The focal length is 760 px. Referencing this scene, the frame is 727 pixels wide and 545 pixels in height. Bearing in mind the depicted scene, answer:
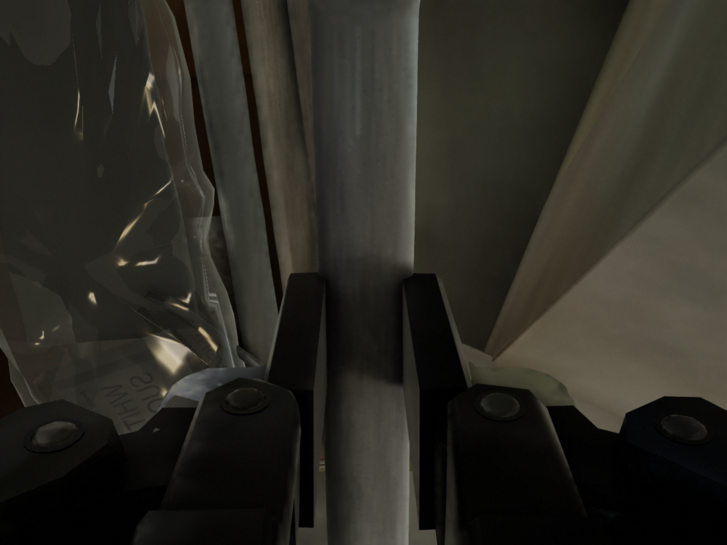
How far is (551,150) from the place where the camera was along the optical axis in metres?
0.612

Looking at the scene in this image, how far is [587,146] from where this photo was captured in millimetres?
438

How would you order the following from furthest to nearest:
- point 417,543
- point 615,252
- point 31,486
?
point 417,543, point 615,252, point 31,486

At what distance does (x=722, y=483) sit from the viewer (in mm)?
70

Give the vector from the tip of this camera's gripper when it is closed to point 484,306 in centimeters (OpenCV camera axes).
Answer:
(9.2, 1.7, 45.4)

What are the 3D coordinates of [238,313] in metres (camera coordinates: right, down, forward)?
(-0.043, 0.014, 0.264)

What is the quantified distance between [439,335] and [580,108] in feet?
1.839

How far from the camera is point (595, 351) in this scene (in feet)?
1.109

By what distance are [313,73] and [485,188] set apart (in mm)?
507

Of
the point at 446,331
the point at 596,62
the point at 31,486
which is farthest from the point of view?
the point at 596,62

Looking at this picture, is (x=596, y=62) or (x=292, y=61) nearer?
(x=292, y=61)

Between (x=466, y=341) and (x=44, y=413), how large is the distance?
0.509m

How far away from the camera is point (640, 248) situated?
8.36 inches

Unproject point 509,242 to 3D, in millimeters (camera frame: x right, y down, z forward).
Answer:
(114, -24, 595)

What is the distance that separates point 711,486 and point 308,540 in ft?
1.672

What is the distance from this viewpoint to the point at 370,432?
0.440 feet

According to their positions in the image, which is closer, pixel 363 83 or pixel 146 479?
pixel 146 479

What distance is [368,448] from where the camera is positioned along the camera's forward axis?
0.136 meters

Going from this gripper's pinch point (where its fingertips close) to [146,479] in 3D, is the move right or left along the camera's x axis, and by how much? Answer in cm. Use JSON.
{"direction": "left", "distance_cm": 2.3}

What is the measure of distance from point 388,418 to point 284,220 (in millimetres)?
127

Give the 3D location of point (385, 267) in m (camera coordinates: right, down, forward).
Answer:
(0.003, -0.001, 0.121)

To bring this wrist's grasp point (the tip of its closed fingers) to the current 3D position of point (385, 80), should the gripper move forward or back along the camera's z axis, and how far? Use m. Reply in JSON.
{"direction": "back", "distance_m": 0.020}

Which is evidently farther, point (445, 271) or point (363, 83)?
point (445, 271)

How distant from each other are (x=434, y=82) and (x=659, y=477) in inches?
22.99

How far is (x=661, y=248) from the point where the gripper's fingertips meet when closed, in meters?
0.112

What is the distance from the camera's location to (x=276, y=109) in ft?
0.769

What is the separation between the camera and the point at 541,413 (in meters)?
0.083
